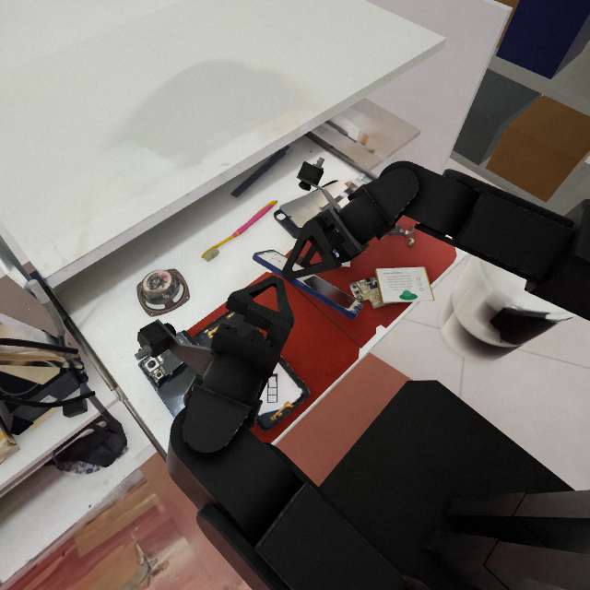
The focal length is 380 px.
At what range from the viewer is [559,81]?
135.2 centimetres

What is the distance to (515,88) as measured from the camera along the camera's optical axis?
1.668m

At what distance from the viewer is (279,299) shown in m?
0.390

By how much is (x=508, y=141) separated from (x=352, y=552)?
1758 mm

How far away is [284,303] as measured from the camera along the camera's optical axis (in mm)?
382

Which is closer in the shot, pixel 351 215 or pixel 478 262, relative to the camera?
pixel 351 215

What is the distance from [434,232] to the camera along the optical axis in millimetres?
449

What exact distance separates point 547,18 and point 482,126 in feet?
1.348

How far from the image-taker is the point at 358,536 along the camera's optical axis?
290 millimetres

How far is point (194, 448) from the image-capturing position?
0.290 meters

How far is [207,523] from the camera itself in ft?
0.916

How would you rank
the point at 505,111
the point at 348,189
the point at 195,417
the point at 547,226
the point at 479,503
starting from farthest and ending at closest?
the point at 505,111
the point at 479,503
the point at 348,189
the point at 547,226
the point at 195,417

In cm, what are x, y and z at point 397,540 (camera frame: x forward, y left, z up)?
(91.2, -24.9, -59.4)

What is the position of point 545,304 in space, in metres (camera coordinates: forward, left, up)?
(1.041, -0.691, -0.027)

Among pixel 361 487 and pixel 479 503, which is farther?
pixel 361 487

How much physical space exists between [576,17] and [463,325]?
1044mm

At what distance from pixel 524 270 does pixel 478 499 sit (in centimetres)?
61.6
